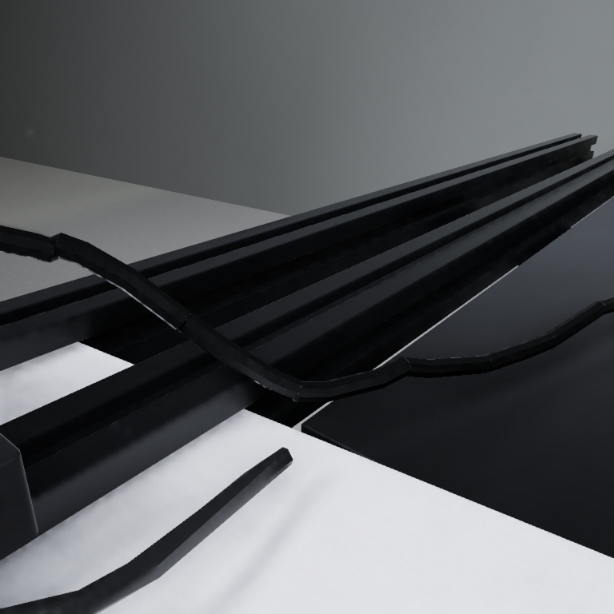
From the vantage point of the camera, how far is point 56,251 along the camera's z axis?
136mm

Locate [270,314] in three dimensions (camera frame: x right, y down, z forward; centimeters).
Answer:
(-1.3, 0.3, 19.7)

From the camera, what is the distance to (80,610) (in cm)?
8.2

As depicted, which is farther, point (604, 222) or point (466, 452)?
point (604, 222)

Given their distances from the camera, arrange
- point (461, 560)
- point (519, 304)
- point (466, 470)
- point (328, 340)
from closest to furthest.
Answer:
point (461, 560), point (466, 470), point (328, 340), point (519, 304)

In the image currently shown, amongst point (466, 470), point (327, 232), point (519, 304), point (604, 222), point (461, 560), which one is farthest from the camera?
point (604, 222)

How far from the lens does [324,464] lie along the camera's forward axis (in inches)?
5.70

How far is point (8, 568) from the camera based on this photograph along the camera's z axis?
113 mm

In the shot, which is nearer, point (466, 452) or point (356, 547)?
point (356, 547)

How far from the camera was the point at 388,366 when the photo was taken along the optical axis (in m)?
0.171

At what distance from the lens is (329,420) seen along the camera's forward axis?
0.181 m

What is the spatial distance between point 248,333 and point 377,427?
5.2cm

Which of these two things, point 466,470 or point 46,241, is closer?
point 46,241

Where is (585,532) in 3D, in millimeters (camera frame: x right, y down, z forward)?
(71, 58, 142)

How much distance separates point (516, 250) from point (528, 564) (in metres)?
0.247

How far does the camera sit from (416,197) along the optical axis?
1.205ft

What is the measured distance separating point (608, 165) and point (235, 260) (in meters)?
0.416

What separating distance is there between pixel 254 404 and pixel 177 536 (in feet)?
0.255

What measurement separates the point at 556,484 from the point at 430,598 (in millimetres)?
67

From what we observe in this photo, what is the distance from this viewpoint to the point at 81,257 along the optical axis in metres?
0.138

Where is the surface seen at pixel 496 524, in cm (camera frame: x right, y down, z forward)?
(4.4, 5.0, 12.8)

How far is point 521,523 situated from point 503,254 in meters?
0.224

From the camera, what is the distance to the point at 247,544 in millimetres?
121
